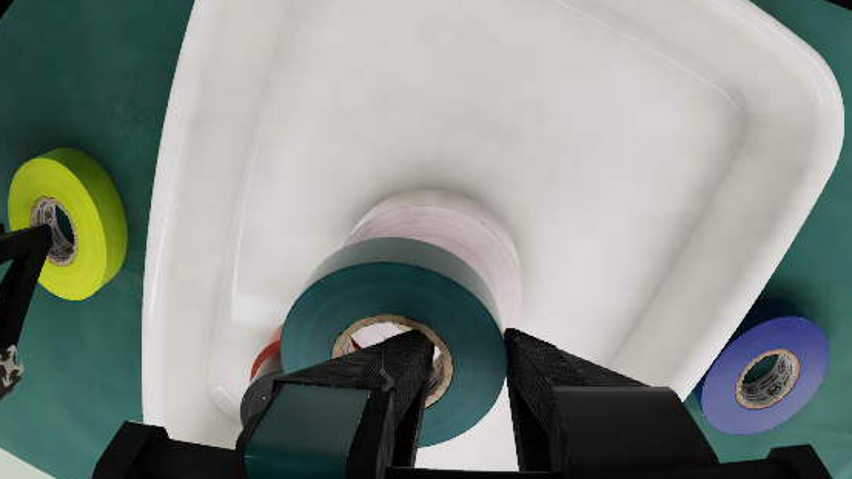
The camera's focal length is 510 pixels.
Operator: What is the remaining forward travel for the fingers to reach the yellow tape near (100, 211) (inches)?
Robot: 1.8 inches
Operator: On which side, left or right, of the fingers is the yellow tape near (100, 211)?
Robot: Left
